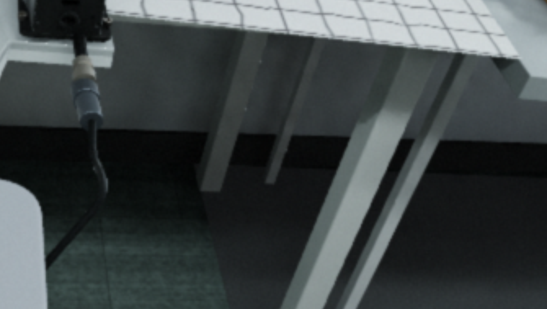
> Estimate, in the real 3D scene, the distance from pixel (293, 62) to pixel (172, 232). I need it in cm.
41 cm
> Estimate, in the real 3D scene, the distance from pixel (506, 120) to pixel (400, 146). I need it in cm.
25 cm
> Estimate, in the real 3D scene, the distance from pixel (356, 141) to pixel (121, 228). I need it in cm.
65 cm
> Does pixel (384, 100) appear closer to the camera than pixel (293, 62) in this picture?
yes
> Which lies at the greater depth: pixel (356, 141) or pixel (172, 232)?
pixel (172, 232)
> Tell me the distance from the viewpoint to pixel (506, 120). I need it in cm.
204 cm
